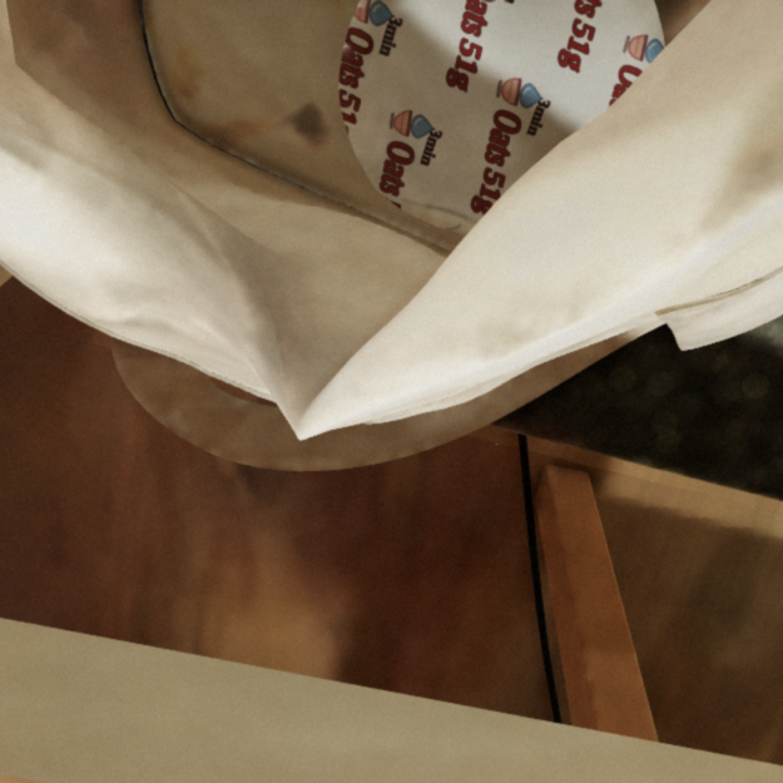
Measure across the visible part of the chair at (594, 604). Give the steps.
Actual size ≈ 5.3 cm
Edges: (553, 615), (621, 598)
Apparent size = √((621 − 553)² + (615 − 598)²) = 70 px
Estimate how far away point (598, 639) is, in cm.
77.7
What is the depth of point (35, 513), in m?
1.02
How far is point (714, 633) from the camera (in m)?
1.10
